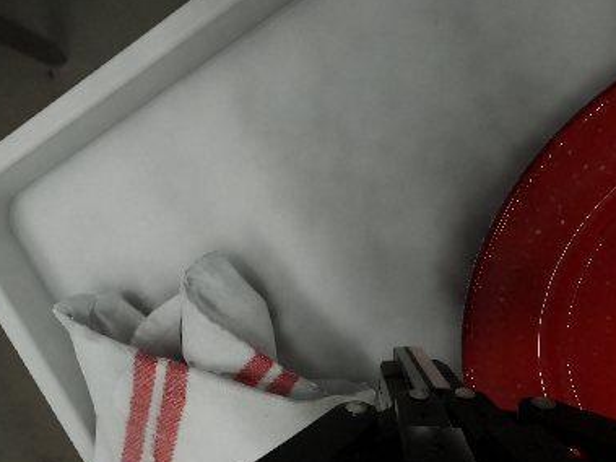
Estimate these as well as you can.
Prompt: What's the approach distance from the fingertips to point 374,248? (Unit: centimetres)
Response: I'd say 5.0 centimetres.

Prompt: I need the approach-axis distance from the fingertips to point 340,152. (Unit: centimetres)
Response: About 5.3 centimetres.

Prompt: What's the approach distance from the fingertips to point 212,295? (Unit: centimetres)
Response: 2.8 centimetres or so.

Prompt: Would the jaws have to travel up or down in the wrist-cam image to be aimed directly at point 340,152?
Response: Up, in the image.

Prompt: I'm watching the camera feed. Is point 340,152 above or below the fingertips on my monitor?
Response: In the image, point 340,152 is above the fingertips.

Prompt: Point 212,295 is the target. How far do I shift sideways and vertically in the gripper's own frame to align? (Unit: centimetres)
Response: Move 7.9 centimetres left and 2.2 centimetres up.

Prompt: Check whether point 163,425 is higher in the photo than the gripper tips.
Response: No.

